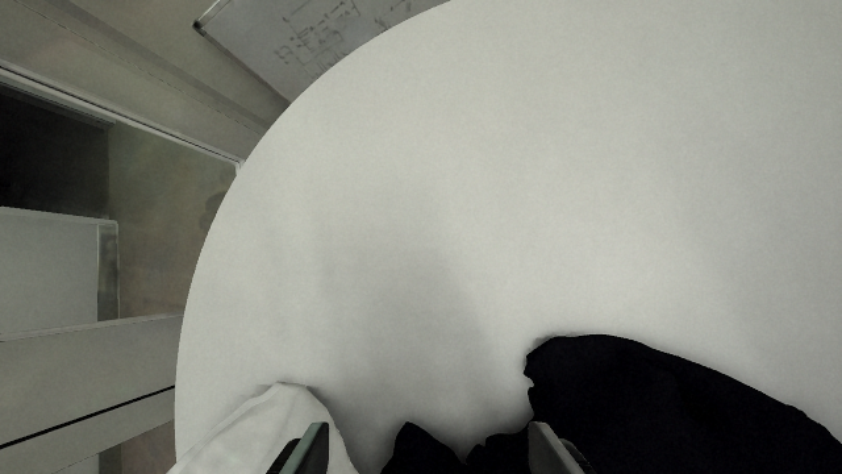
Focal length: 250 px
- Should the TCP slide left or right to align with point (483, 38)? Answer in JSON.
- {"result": "right"}
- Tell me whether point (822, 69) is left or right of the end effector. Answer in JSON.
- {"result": "right"}
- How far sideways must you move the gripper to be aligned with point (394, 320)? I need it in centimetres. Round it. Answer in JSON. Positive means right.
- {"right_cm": -3}
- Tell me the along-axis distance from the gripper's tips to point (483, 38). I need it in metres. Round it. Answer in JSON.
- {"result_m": 0.15}
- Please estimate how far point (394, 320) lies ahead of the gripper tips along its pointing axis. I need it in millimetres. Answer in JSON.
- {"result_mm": 155}
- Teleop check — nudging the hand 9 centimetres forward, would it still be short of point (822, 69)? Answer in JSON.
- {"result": false}
